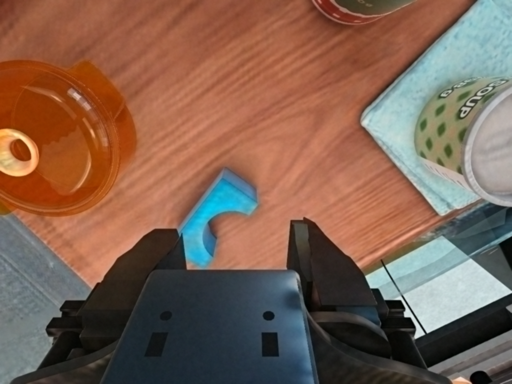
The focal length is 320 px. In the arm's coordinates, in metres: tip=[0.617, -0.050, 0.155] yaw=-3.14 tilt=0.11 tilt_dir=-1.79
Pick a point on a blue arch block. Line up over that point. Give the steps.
Blue arch block: pixel (218, 198)
Going straight down, the gripper lands at: (241, 174)
Error right in the picture ≈ -0.015 m
Error up in the picture ≈ -0.007 m
Picture right, in the arm's axes = (cos(yaw), sin(yaw)) = (cos(-3.14), sin(-3.14)) = (-1.000, -0.002)
Picture up, in the arm's axes = (-sin(yaw), cos(yaw)) = (0.002, -1.000)
Move = error right × picture right + error up × picture up = -0.015 × (-1.000, -0.002) + (-0.007) × (0.002, -1.000) = (0.015, 0.007) m
Target = tip + move = (0.617, -0.050) + (0.015, 0.007) = (0.632, -0.043) m
Distance to move = √(0.015² + 0.007²) = 0.017 m
Lined up before moving (within 0.02 m)? 0.017 < 0.02, so yes
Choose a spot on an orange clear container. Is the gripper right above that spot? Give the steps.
Orange clear container: pixel (118, 100)
Going straight down, the gripper lands at: (241, 174)
Error right in the picture ≈ -0.067 m
Error up in the picture ≈ 0.053 m
Picture right, in the arm's axes = (cos(yaw), sin(yaw)) = (cos(-3.14), sin(-3.14)) = (-1.000, -0.002)
Picture up, in the arm's axes = (-sin(yaw), cos(yaw)) = (0.002, -1.000)
Move = error right × picture right + error up × picture up = -0.067 × (-1.000, -0.002) + 0.053 × (0.002, -1.000) = (0.067, -0.053) m
Target = tip + move = (0.617, -0.050) + (0.067, -0.053) = (0.684, -0.103) m
Distance to move = √(0.067² + (-0.053)²) = 0.085 m
Lined up (within 0.02 m)? 0.085 ≥ 0.02, so no
